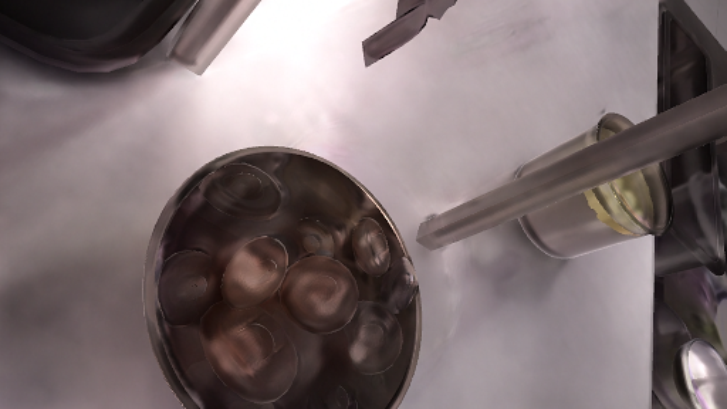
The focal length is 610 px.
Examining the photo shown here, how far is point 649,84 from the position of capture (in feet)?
3.140

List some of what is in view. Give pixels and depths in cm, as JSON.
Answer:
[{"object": "steel container", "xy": [572, 236], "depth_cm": 59.2}]

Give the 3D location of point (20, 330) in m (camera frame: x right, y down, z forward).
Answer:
(-0.183, 0.067, 0.326)

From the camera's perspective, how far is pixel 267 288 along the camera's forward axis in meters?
0.310

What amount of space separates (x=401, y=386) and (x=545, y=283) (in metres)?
0.311

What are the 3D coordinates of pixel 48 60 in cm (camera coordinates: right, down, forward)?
(-18.4, -8.4, 35.9)

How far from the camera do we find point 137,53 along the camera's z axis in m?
0.395

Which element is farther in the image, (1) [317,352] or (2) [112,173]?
(2) [112,173]

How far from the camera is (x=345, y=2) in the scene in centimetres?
57.9

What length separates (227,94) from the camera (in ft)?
1.510

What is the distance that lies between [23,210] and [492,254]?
0.397 m

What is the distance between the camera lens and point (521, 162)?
2.193 feet

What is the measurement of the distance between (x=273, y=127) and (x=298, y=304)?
0.650 feet

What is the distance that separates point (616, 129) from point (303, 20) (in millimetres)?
334

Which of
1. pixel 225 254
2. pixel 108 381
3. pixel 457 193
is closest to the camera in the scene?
pixel 225 254

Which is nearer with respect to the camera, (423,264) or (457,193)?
(423,264)

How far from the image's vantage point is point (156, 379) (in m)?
0.360

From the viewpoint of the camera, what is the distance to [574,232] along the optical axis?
1.929 feet
